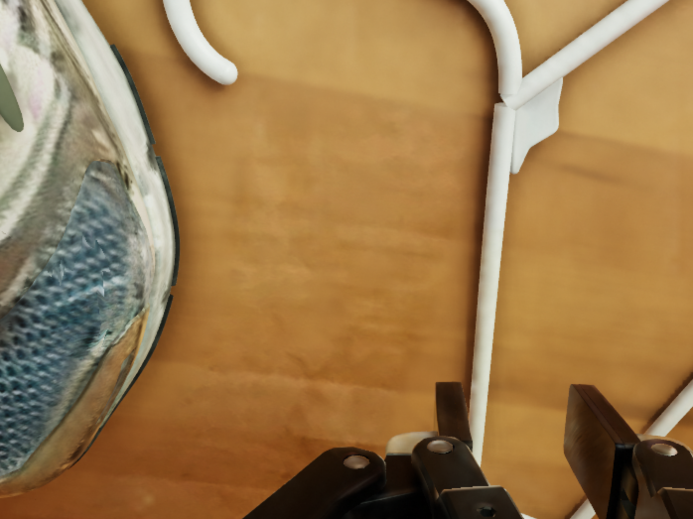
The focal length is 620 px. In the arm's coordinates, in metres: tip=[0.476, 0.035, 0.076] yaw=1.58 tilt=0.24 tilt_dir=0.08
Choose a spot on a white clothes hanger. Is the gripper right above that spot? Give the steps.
White clothes hanger: at (536, 109)
Where the gripper would land: (481, 308)
Offset right in the picture ~ 0.011 m
Offset up in the picture ~ 0.070 m
Picture right, in the arm's axes = (cos(yaw), sin(yaw)) = (cos(1.58), sin(1.58)) = (-0.009, 1.000)
Picture up, in the arm's axes = (-sin(yaw), cos(yaw)) = (-1.000, -0.009)
Move = offset right * picture right + offset up * picture up = 0.011 * (-0.009, 1.000) + 0.070 * (-1.000, -0.009) = (-0.070, 0.010) m
Goal = tip + move = (0.476, 0.035) + (-0.070, 0.010) = (0.406, 0.045) m
Distance to move = sqrt((-0.070)**2 + 0.010**2) = 0.071 m
Lined up (within 0.02 m)? 0.071 >= 0.02, so no
